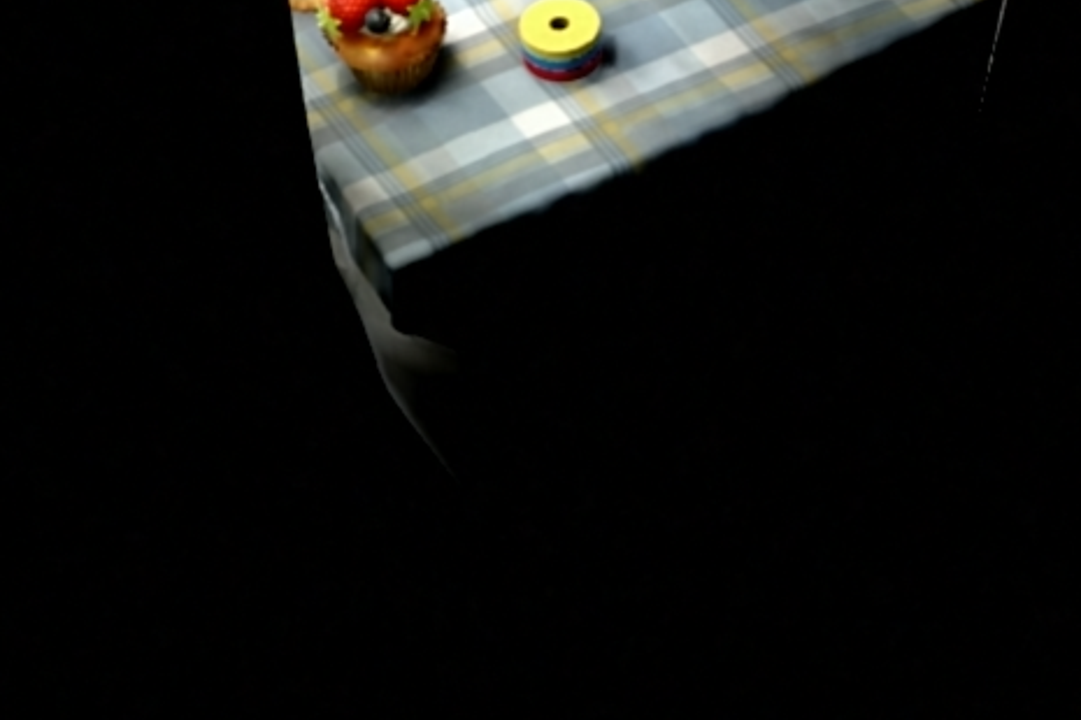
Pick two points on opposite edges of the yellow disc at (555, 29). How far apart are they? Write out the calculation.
Physical size ≈ 4.3 cm
Edges: (521, 29), (599, 29)
Size in the image = 599 - 521 = 78 px
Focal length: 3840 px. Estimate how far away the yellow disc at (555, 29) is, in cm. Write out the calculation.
Distance = focal length × physical size / size in the image = 3840 × 4.3 / 78 = 211.7 cm
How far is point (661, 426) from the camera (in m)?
2.92
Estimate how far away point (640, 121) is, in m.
2.08
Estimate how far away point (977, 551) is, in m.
2.81
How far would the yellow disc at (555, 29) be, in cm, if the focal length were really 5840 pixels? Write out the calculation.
Distance = focal length × physical size / size in the image = 5840 × 4.3 / 78 = 321.9 cm
